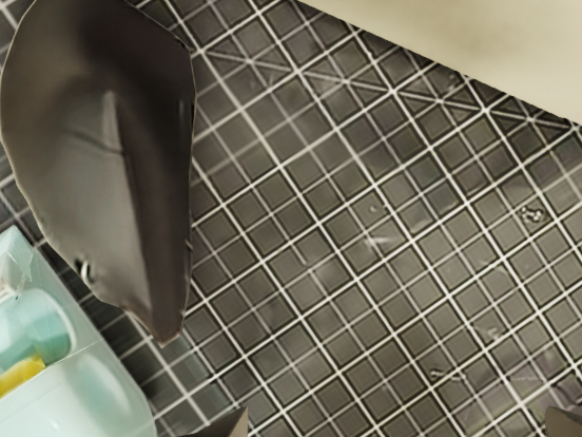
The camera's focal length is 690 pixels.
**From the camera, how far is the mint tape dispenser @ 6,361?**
237 millimeters

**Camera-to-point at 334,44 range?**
254 millimeters

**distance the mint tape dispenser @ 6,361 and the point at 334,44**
158 millimeters

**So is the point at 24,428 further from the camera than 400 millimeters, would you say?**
nope

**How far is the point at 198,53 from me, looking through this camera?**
253 millimeters

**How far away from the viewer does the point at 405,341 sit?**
258 millimeters

